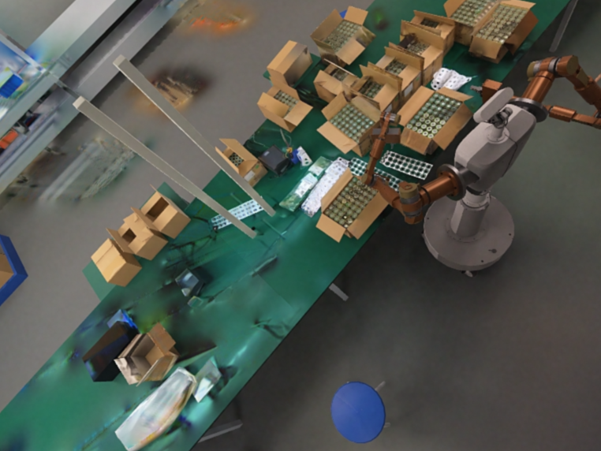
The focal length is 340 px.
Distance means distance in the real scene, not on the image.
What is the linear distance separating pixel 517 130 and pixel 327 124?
3.764 ft

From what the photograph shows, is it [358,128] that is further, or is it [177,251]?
[177,251]

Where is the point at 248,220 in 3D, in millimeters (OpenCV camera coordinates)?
(-364, -36, 2318)

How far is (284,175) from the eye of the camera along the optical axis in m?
2.36

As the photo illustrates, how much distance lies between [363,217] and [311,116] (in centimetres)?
98.3

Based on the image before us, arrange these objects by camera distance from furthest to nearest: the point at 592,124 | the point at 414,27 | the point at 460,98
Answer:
the point at 414,27, the point at 460,98, the point at 592,124

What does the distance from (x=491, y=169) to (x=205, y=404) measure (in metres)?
1.92

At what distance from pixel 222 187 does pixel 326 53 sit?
1260 millimetres

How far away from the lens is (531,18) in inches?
80.51

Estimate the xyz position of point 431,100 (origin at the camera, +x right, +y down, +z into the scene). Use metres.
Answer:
(0.791, -0.758, 2.031)

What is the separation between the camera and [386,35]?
252.7 centimetres

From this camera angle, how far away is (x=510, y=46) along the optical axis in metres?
2.02

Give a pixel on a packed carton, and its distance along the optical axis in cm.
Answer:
(325,90), 233.7 cm

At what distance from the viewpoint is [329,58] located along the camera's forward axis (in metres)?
2.52

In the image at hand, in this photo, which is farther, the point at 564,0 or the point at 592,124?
the point at 564,0

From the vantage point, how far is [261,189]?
2377 millimetres

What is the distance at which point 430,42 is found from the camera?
215.8 cm

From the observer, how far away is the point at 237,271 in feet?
7.21

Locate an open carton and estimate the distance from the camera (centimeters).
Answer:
[158, 352], 216.1 centimeters
